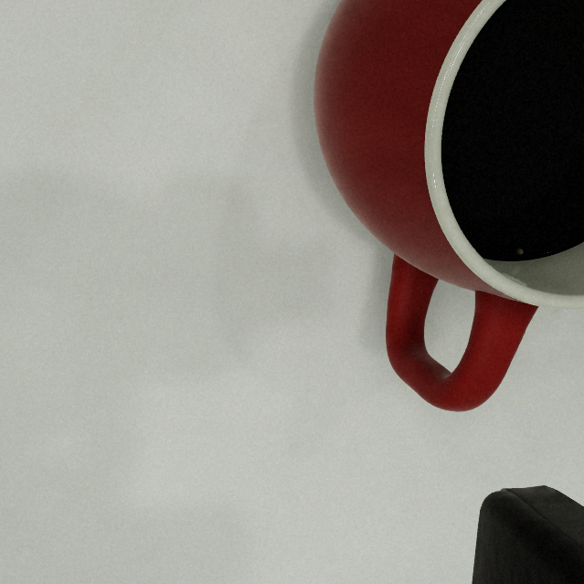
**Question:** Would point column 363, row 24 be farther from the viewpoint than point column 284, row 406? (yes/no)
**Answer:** No.

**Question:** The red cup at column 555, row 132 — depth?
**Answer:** About 9.4 inches.

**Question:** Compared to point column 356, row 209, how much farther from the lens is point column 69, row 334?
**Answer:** About 1.6 inches.

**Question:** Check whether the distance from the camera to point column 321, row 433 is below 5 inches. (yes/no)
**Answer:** No.

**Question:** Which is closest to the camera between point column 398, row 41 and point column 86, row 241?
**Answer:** Point column 398, row 41.

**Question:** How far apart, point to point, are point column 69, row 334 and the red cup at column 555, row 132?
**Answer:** About 5.6 inches.

